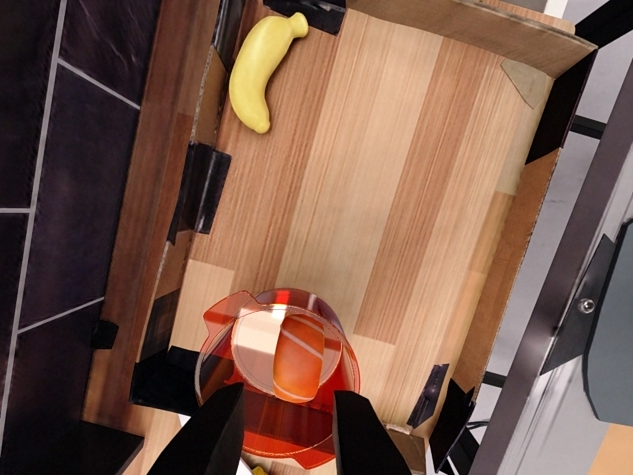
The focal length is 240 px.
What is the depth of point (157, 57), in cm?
14.4
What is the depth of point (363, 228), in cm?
15.4
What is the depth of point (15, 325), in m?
0.112
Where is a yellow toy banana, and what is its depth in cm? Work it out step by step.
Pixel: (256, 56)
Endpoints: (241, 120), (283, 17)
Size in pixels = √((283 - 241)² + (120 - 17)²) = 111 px
Real size ≈ 5.8 cm
Depth = focal length · real size / size in pixels = 240 · 5.8 / 111 = 12.5 cm
